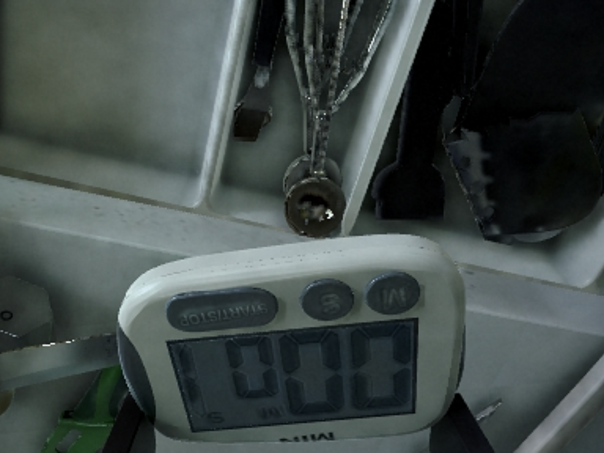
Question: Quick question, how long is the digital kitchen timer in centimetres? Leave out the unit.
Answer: 8.6

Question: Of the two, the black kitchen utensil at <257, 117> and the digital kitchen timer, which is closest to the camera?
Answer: digital kitchen timer

